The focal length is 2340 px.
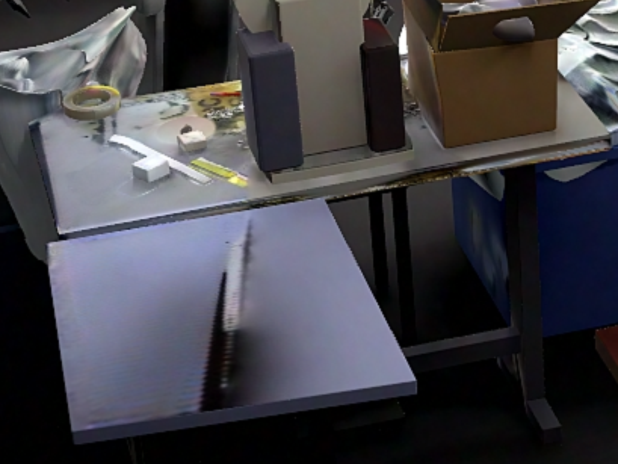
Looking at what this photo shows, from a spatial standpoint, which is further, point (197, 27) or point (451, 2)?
point (197, 27)

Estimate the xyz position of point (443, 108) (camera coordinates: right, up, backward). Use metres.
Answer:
(0.253, 0.233, -4.389)

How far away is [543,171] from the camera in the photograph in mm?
4975

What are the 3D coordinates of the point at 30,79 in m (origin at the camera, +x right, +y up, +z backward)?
(-0.557, 0.306, -4.693)

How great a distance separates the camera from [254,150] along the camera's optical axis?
438.6 cm

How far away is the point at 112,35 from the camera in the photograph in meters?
4.782

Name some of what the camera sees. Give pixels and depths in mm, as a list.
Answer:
- tape roll (94, 112): 4666 mm
- off-white machine (289, 70): 4272 mm
- brown cardboard box (481, 80): 4378 mm

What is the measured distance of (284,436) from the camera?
4392 millimetres

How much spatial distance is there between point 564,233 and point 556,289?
13.9cm

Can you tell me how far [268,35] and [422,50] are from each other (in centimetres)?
33.3

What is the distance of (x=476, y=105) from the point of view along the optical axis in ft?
14.445

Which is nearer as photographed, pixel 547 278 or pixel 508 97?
pixel 508 97

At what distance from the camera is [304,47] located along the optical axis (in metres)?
4.298

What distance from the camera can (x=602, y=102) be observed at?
195.92 inches

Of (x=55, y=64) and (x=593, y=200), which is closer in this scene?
(x=55, y=64)

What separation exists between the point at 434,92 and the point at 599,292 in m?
0.933

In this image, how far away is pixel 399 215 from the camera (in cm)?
506.8

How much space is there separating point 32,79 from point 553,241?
1.200 meters
